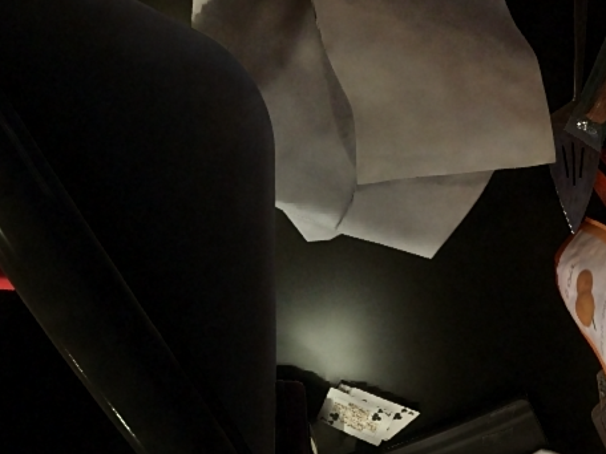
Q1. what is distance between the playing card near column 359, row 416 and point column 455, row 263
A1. 21.2 centimetres

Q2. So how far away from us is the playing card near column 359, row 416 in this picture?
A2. The playing card near column 359, row 416 sits about 53.2 centimetres away.

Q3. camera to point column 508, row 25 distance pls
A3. 34.9 centimetres, roughly.

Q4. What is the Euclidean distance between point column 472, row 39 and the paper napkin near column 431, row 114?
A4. Straight line: 6.9 centimetres.

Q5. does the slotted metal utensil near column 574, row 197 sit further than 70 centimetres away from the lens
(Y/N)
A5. N

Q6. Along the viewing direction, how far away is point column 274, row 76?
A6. It's 38.7 centimetres away.

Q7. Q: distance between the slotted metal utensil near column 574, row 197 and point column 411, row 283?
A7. I get 17.9 centimetres.

